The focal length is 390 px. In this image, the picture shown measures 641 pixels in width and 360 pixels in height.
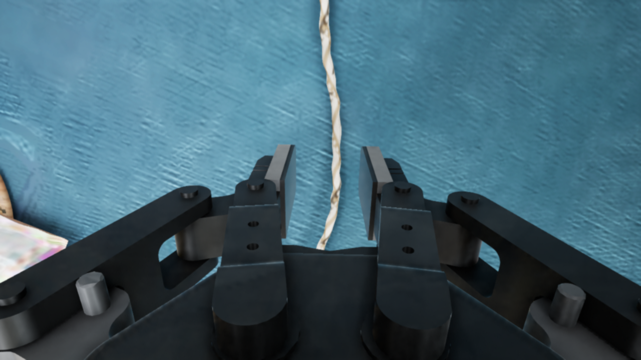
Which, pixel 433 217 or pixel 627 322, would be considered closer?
pixel 627 322

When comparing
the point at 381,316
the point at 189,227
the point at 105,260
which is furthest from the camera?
the point at 189,227

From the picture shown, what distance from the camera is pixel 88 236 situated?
0.092m

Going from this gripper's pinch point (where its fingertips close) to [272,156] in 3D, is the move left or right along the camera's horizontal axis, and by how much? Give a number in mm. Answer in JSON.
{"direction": "left", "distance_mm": 22}

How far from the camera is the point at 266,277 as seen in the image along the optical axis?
0.068 metres

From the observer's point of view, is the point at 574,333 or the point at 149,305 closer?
the point at 574,333

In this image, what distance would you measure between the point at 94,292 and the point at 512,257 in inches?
3.61

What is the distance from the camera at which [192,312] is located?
72 millimetres

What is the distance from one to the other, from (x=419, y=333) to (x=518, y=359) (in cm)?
1.9

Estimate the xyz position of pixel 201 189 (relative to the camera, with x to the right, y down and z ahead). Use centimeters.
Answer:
(-3.5, 0.3, 11.6)

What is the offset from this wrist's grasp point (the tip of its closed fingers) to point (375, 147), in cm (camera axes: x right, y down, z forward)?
(1.9, -1.0, -0.3)

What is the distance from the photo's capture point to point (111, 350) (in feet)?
0.210

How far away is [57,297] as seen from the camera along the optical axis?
0.076m

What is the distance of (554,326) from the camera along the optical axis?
79 millimetres

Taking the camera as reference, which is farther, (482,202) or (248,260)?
(482,202)

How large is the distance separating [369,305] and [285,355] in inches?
0.77

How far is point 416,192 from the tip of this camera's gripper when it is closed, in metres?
0.048

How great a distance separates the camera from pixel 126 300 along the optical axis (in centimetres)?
8.4

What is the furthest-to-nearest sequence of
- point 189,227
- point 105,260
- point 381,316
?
point 189,227
point 105,260
point 381,316

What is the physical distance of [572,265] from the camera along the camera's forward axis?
85mm

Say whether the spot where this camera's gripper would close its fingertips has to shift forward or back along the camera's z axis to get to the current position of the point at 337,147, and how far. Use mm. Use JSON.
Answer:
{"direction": "forward", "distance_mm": 51}

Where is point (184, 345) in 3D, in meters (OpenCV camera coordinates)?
(-0.023, 0.027, 0.065)

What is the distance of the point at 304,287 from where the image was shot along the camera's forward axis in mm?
79

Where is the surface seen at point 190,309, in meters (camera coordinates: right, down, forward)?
(-0.024, 0.024, 0.073)

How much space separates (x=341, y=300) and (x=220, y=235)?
52mm
